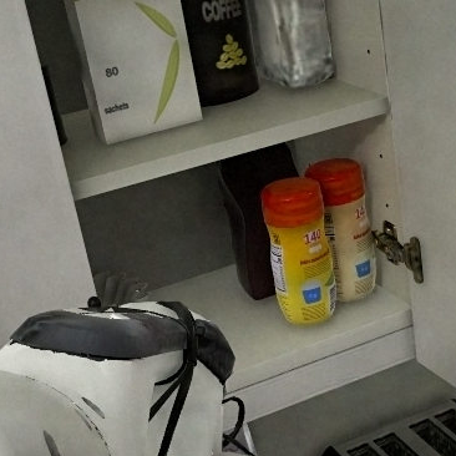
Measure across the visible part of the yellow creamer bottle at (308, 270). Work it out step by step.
True size ≈ 7.2 cm
Edge pixels: (274, 276), (332, 267)
Apparent size = √((332 - 274)² + (276 - 267)²) = 59 px
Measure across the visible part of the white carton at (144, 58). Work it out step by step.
True size ≈ 12.4 cm
Edge pixels: (81, 73), (189, 48)
Apparent size = √((189 - 81)² + (73 - 48)²) = 111 px
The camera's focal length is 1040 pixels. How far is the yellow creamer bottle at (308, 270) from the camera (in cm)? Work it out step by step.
Depth = focal length · true size / apparent size = 1040 · 7.2 / 59 = 126.9 cm
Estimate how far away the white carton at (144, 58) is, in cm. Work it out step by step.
Depth = focal length · true size / apparent size = 1040 · 12.4 / 111 = 116.2 cm
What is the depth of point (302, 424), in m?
1.651
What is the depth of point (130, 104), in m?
1.160
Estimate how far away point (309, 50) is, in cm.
125.9
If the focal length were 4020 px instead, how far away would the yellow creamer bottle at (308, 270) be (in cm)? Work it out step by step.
Depth = focal length · true size / apparent size = 4020 · 7.2 / 59 = 490.6 cm
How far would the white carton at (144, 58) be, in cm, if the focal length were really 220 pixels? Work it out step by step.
Depth = focal length · true size / apparent size = 220 · 12.4 / 111 = 24.6 cm
